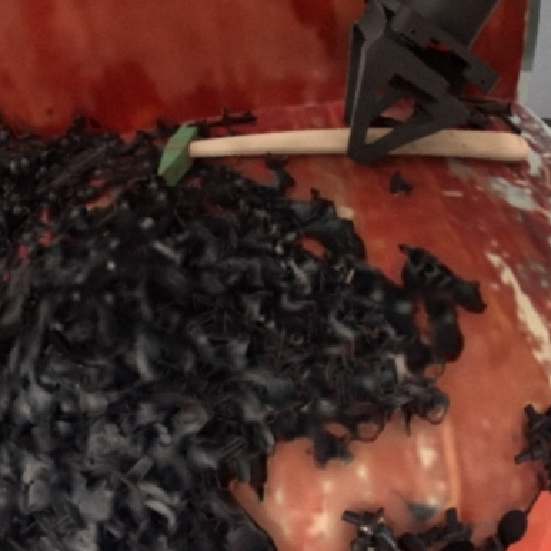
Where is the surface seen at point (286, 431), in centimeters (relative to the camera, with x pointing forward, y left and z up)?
(11.4, -0.5, -5.9)

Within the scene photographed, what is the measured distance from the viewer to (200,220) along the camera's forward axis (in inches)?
6.64

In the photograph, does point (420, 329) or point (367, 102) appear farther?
point (367, 102)

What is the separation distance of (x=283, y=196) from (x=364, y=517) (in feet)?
0.54

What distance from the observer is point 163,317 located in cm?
12.4

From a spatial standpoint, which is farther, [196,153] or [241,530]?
[196,153]

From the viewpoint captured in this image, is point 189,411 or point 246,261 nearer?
point 189,411

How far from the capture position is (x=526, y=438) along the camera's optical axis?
94 mm

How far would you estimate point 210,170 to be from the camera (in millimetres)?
223

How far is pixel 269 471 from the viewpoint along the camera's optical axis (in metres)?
0.11

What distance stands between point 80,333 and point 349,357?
0.368 ft

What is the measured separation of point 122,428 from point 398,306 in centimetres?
12.4

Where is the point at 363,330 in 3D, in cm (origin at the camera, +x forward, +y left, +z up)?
(12.8, -3.5, -2.2)

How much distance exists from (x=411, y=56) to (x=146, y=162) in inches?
7.62

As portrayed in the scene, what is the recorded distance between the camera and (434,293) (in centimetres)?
14.1

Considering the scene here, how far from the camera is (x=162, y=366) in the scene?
4.87 inches

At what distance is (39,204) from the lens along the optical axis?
0.20 m

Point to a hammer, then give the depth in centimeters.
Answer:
(283, 142), 21.1 centimeters
